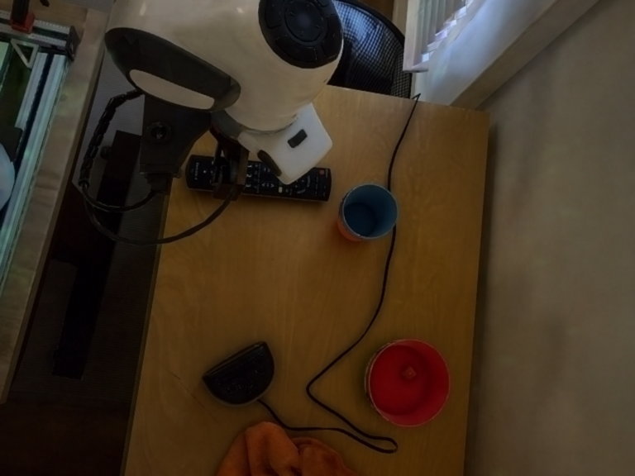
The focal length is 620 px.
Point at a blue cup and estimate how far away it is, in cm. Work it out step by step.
Position in the image: (381, 212)
Endpoints: (344, 199), (395, 224)
Span in pixels = √((395 − 344)² + (224 − 199)²) = 57 px
Physical span ≈ 8.2 cm
Distance = focal length × physical span ÷ span in pixels = 620 × 8.2 ÷ 57 = 89.2 cm
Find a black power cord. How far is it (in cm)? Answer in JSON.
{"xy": [295, 429], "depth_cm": 85.1}
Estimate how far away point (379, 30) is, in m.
1.401
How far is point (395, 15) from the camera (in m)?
1.835
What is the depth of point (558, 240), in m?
0.789
